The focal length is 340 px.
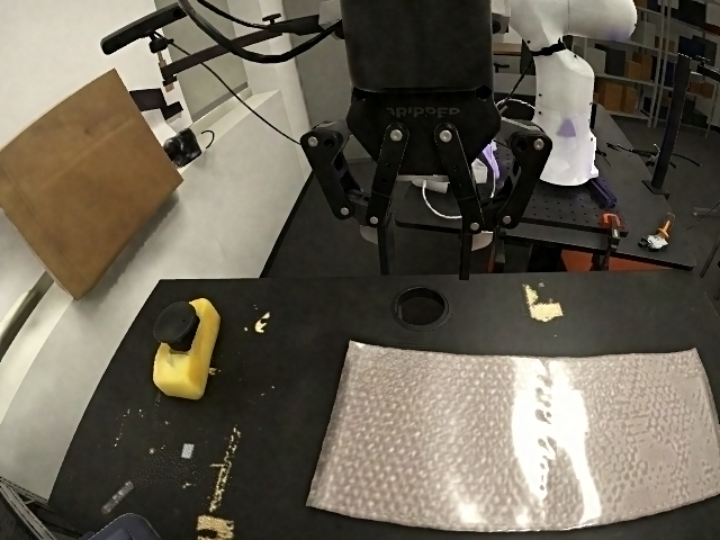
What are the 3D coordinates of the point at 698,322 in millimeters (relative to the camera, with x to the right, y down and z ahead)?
(532, 82, 341)

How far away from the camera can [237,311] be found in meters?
0.523

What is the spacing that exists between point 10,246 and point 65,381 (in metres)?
0.391

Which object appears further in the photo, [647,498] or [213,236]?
[213,236]

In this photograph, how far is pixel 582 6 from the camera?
33.4 centimetres

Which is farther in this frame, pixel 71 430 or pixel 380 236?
pixel 71 430

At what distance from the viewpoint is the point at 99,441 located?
1.181 ft

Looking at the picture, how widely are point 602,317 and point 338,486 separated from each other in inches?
16.23

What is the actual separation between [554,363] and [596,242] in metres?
0.270

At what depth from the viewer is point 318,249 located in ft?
5.965

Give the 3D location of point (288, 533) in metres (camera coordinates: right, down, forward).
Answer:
(-0.074, 0.273, 0.273)

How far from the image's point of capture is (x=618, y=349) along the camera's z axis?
1.171 ft

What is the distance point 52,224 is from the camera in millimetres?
539

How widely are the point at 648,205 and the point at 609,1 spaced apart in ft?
1.417

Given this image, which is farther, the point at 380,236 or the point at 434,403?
the point at 434,403

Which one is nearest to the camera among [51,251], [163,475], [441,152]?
[441,152]

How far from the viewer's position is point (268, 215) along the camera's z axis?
5.743ft

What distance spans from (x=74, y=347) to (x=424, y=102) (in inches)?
35.79

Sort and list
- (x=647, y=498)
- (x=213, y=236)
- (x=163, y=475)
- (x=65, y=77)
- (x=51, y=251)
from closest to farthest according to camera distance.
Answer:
(x=647, y=498)
(x=163, y=475)
(x=51, y=251)
(x=65, y=77)
(x=213, y=236)

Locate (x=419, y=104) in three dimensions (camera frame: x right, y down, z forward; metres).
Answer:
(0.030, -0.084, 0.157)

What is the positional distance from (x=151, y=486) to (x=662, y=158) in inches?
43.35

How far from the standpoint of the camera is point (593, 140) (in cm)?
51.2

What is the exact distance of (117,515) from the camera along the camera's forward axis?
0.911 feet
